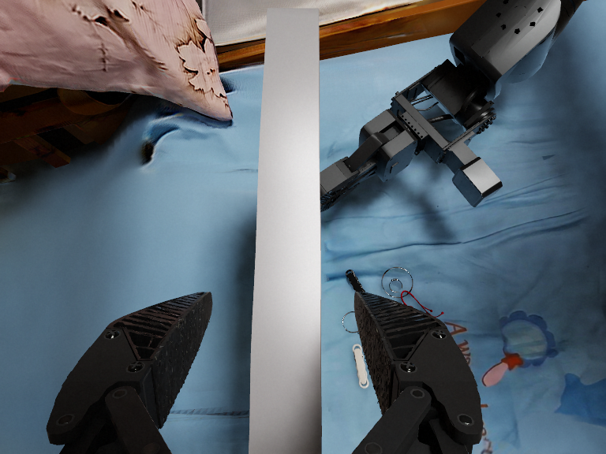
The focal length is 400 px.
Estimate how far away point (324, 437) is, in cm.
51.1
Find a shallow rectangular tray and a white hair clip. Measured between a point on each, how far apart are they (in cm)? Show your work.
Shallow rectangular tray: at (293, 44), depth ≈ 28.2 cm
White hair clip: at (360, 372), depth ≈ 53.5 cm
Gap across the image ≈ 33.8 cm
Depth gap = 53.5 - 28.2 = 25.3 cm
Distance = √(gap across the image² + depth gap²) = √(33.8² + 25.3²) = 42.2 cm
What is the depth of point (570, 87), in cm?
61.8
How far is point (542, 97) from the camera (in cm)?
61.5
